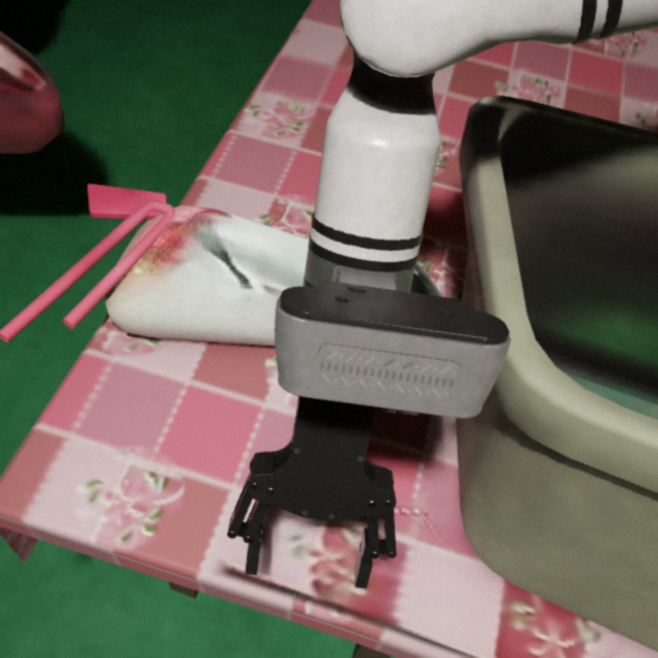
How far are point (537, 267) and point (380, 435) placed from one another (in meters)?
0.200

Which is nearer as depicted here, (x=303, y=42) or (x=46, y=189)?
(x=303, y=42)

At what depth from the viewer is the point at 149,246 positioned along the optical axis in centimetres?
70.8

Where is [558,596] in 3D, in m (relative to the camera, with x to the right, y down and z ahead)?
(0.175, 0.204, 0.585)

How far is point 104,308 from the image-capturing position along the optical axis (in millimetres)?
1554

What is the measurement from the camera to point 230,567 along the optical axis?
23.77 inches

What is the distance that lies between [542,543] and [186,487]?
29.0 centimetres

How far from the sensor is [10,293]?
155.1cm

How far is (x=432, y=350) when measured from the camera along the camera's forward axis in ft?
1.022

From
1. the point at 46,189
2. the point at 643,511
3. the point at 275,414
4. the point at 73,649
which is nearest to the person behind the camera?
the point at 643,511

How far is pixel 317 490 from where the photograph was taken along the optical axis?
0.447m

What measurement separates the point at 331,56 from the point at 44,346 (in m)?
0.835

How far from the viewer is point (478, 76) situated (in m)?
1.012

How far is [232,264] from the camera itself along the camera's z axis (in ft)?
2.293

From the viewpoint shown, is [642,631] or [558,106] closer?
[642,631]

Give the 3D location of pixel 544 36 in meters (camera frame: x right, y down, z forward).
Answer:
(0.094, -0.128, 0.336)

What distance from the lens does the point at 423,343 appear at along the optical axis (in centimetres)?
31.0

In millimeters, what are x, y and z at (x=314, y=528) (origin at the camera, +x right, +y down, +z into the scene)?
(-12, 164, 628)

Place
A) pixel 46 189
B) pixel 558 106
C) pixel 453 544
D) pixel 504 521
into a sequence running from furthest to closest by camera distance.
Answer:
1. pixel 46 189
2. pixel 558 106
3. pixel 453 544
4. pixel 504 521

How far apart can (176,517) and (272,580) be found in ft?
0.311

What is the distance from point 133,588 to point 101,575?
5.9 centimetres

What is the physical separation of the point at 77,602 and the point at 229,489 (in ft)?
2.499
